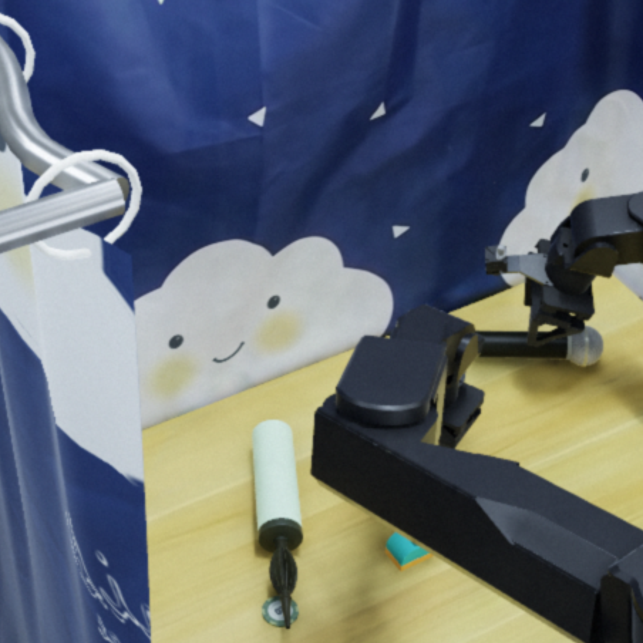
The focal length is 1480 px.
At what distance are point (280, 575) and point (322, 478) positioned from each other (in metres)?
0.324

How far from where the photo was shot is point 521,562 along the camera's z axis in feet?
3.623

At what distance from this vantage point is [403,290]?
6.183ft

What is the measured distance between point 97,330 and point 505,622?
1021 millimetres

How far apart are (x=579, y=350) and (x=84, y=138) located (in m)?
0.718

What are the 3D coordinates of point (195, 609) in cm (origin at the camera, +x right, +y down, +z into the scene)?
(-13.5, 30.9, 158.0)

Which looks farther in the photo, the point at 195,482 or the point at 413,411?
the point at 195,482

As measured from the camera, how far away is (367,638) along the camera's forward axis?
5.127 ft

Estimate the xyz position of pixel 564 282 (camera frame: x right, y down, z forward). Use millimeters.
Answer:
(283, -46, 1735)

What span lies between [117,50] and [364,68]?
0.293 m

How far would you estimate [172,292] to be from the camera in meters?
1.657

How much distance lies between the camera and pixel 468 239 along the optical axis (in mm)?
1895

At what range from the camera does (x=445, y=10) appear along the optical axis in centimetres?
162.7

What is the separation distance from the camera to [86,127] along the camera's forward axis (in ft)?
4.750

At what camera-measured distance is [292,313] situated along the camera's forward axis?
5.895ft

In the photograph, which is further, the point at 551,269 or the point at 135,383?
the point at 551,269

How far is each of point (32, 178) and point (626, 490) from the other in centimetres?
77.8

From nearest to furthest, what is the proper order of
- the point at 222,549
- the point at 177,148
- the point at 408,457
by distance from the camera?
the point at 408,457 → the point at 177,148 → the point at 222,549

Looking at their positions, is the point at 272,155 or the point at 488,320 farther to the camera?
the point at 488,320

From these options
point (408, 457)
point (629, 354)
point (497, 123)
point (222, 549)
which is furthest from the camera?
point (629, 354)

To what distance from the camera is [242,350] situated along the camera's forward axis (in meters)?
1.787

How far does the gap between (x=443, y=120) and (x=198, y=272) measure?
338 mm

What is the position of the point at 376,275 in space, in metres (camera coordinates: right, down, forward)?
(0.068, -0.057, 1.841)
